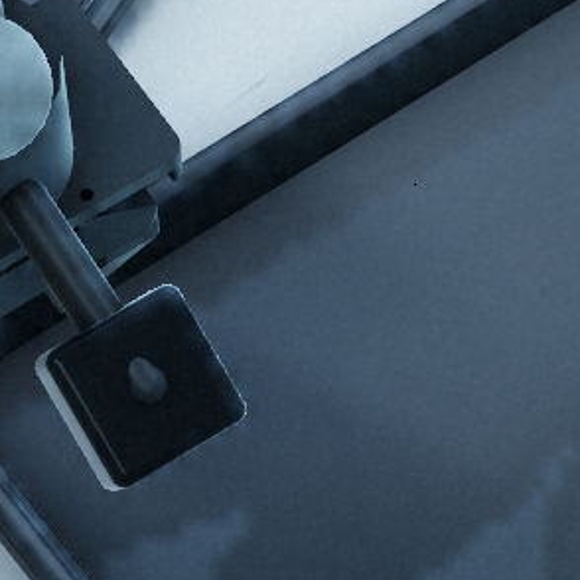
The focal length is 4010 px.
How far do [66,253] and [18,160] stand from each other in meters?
0.028

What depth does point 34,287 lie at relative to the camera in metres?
1.118

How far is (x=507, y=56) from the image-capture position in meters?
1.397

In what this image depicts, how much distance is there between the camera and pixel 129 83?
3.677ft

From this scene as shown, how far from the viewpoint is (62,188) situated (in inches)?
43.41

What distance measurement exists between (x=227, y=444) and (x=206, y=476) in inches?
0.54

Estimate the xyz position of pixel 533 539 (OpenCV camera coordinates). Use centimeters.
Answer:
(7.9, 8.1, 130.4)

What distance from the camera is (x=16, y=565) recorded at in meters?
1.295

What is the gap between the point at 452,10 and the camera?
4.539ft

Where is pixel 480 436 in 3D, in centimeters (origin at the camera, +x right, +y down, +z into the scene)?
(6.3, 4.8, 132.2)

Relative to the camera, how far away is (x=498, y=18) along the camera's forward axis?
4.569 ft

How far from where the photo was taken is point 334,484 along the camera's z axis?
1311mm

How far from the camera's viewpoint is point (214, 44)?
139.9 cm

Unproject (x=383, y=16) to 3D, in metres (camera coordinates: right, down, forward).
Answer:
(0.033, -0.096, 1.407)

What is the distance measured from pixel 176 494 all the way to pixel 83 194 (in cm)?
22.1
